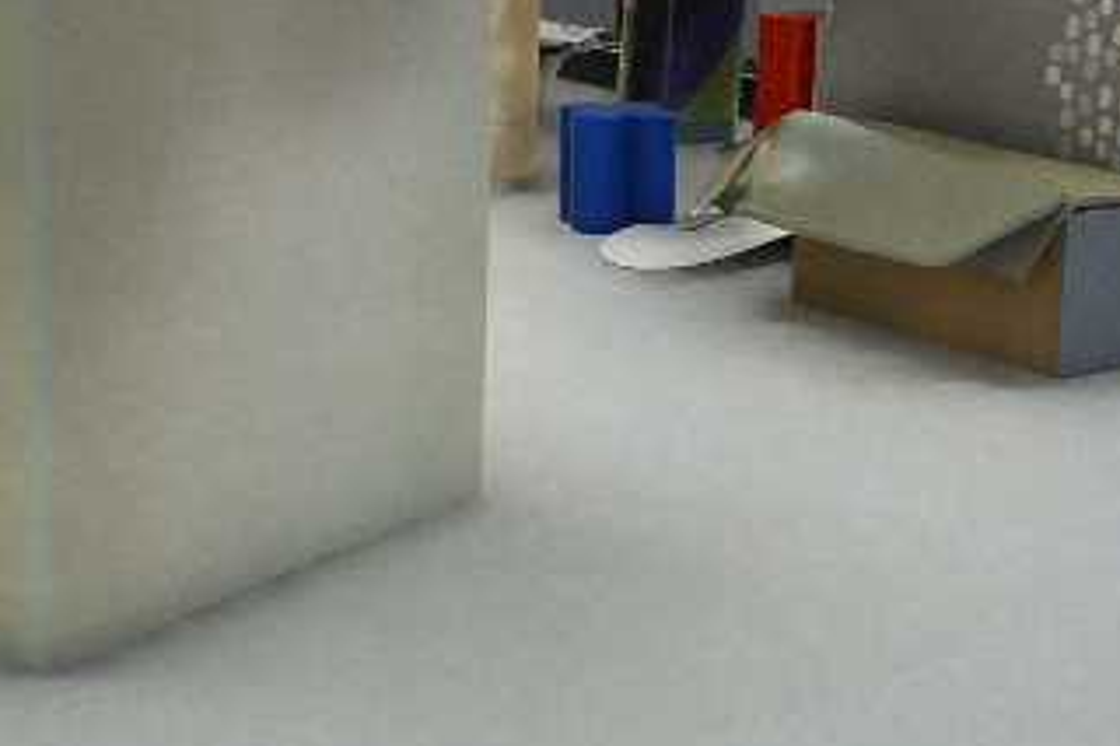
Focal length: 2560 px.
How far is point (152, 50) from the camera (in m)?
0.447
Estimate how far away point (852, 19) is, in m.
0.757
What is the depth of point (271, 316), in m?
0.488
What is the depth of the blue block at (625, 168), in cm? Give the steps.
Real size ≈ 4.1 cm
Edge pixels: (560, 168), (674, 168)
Apparent size = 674 - 560 = 114 px
Distance = focal length * real size / apparent size = 2560 * 4.1 / 114 = 92.1 cm
